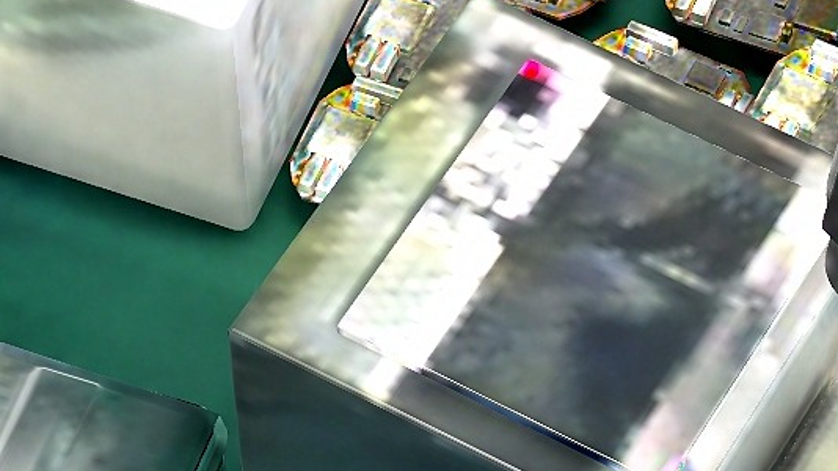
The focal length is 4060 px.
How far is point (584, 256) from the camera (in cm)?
108.2
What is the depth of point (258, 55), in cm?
121.8
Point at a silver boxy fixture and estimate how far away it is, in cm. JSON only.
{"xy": [570, 310], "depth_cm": 107.3}
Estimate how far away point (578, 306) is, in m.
1.07
